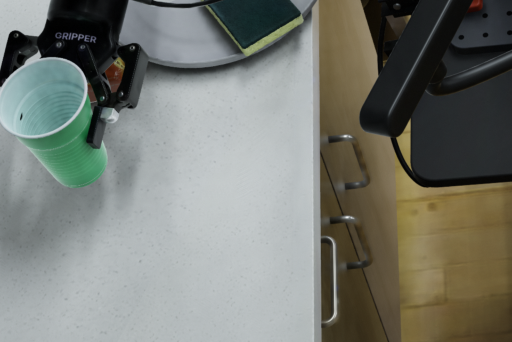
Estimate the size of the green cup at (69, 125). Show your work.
Physical size ~ 13.1 cm
Edges: (14, 71), (107, 162)
Size in the image = sqrt((107 - 14)**2 + (162 - 71)**2) = 130 px
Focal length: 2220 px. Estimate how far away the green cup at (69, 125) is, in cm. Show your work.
Distance from the camera = focal length * physical size / size in the image = 2220 * 13.1 / 130 = 223.7 cm
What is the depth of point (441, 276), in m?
3.081
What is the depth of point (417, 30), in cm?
192.4
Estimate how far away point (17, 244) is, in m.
2.246
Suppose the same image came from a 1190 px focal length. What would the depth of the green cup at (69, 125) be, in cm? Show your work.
Distance from the camera = focal length * physical size / size in the image = 1190 * 13.1 / 130 = 119.9 cm
